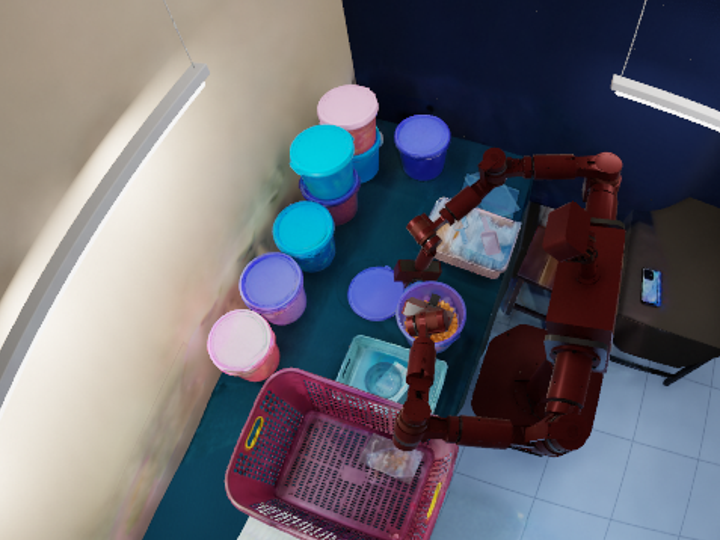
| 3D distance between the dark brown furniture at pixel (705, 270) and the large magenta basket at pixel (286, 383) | 1.8 m |
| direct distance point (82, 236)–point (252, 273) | 0.8 m |
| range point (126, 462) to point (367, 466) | 0.8 m |
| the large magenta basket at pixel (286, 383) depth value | 1.4 m |
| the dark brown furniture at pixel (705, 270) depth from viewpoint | 1.7 m |
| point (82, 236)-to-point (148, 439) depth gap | 0.7 m |
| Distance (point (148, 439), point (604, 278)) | 1.4 m |
